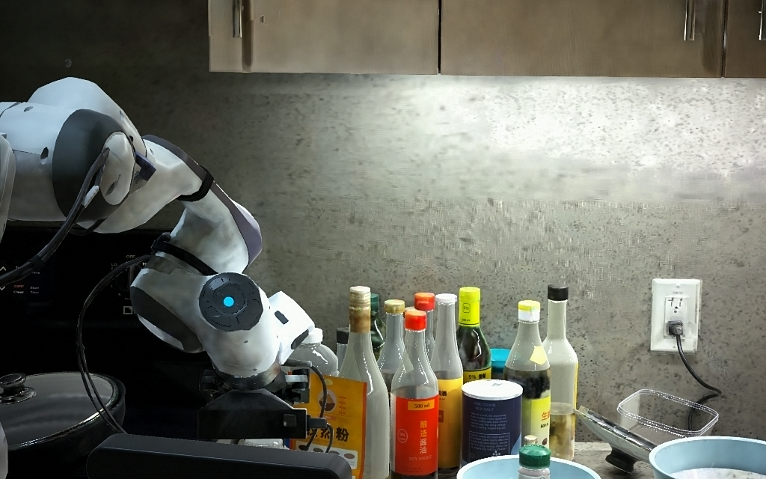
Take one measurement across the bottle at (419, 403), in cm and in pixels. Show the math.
True size ≈ 6.7 cm
Endpoints: (390, 403), (438, 404)
Size in pixels = √((438 - 390)² + (404 - 403)²) = 48 px
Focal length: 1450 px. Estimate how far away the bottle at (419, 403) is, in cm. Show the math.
Distance from the camera = focal length × true size / size in pixels = 1450 × 6.7 / 48 = 202.4 cm
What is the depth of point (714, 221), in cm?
218.4
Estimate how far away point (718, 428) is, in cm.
224.1
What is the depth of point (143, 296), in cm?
166.9
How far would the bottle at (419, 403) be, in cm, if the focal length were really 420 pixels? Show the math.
Distance from the camera = focal length × true size / size in pixels = 420 × 6.7 / 48 = 58.6 cm
